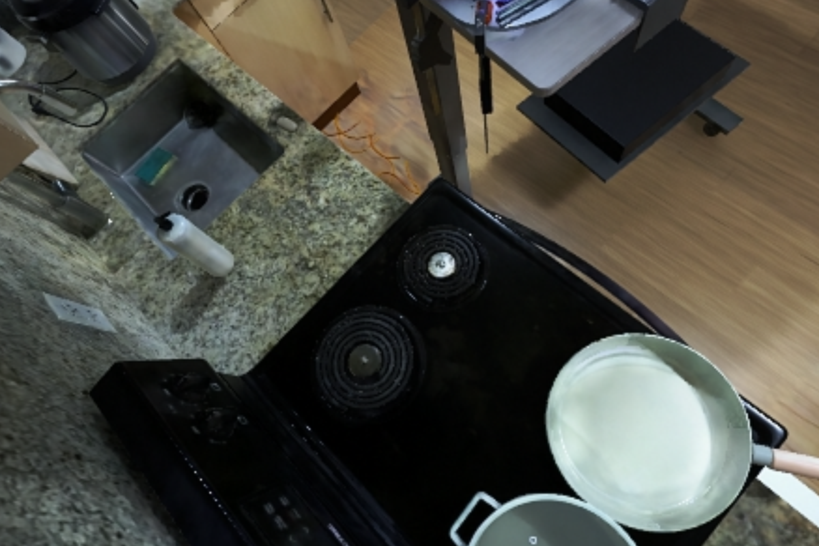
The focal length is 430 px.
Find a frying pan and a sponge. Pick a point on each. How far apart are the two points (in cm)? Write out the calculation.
Frying pan: pixel (632, 436), depth ≈ 68.6 cm
Sponge: pixel (152, 167), depth ≈ 129.4 cm
Gap in the image plane ≈ 131.4 cm
Depth gap = 129.4 - 68.6 = 60.8 cm
Total distance = √(gap in the image plane² + depth gap²) = √(131.4² + 60.8²) = 144.8 cm
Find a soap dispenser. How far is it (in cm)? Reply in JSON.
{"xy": [199, 247], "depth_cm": 88.7}
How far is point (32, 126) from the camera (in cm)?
126.4
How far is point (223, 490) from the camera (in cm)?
52.0
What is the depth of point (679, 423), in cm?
68.0
